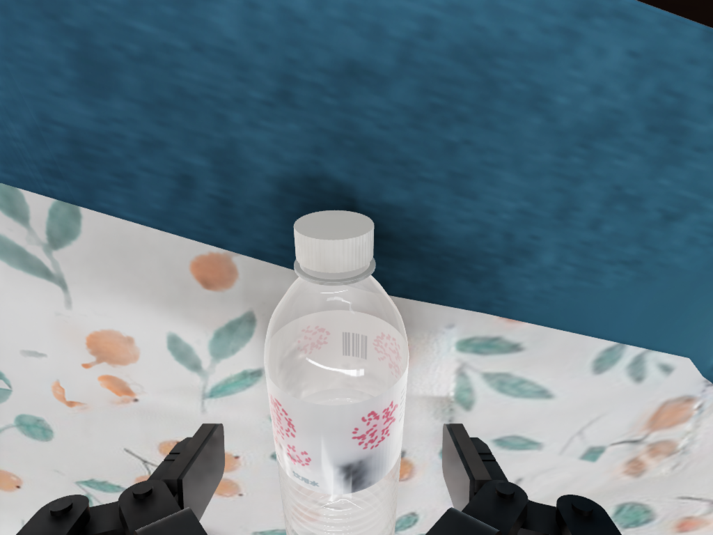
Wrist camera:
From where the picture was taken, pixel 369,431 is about 166mm away.
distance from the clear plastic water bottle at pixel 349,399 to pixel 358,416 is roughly 10mm
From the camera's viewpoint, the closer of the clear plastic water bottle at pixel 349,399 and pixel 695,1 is the clear plastic water bottle at pixel 349,399.
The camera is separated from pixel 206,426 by 151mm.
